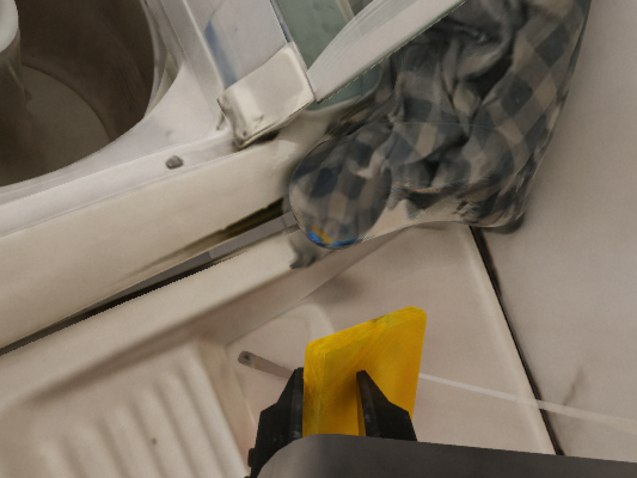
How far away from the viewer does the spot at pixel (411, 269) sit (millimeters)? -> 438 millimeters.
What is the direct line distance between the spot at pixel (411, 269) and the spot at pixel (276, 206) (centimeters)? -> 21.1 centimeters.
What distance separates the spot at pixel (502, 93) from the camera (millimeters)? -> 247 millimeters.
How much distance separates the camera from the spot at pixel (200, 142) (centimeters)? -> 26.8 centimeters.
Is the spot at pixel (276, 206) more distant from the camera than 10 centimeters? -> Yes.
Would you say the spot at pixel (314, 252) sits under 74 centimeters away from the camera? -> Yes.
